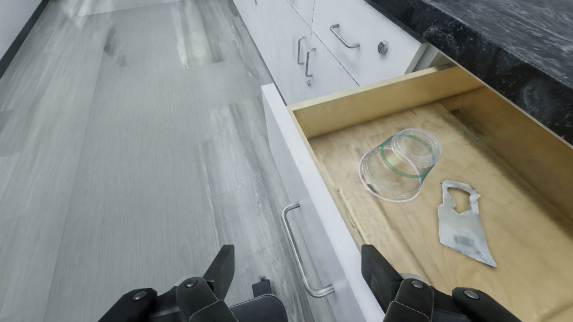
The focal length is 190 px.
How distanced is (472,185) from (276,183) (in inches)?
33.73

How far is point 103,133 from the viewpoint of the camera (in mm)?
1276

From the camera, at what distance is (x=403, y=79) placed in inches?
12.09

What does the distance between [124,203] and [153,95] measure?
0.853 m

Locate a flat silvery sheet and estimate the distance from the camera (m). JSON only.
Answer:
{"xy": [458, 236], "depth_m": 0.258}

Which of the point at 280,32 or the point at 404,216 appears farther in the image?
the point at 280,32

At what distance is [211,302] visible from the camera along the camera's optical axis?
7.5cm

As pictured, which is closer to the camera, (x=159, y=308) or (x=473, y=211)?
(x=159, y=308)

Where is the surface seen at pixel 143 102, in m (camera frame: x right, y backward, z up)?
(-1.055, -1.426, 0.436)

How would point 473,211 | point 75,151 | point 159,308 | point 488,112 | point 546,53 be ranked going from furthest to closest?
1. point 75,151
2. point 488,112
3. point 473,211
4. point 546,53
5. point 159,308

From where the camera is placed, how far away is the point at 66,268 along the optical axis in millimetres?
874

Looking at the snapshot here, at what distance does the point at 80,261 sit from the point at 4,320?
28.6 cm

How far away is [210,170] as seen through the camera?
112.5cm

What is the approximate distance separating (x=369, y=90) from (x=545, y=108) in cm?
18.4

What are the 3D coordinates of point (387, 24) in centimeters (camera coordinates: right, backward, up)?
(19.3, -36.9, 26.2)

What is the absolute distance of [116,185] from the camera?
3.551ft

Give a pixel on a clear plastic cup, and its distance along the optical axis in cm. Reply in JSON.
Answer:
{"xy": [380, 165], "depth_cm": 27.4}

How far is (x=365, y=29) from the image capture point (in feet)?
1.401

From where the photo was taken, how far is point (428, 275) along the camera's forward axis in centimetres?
23.8
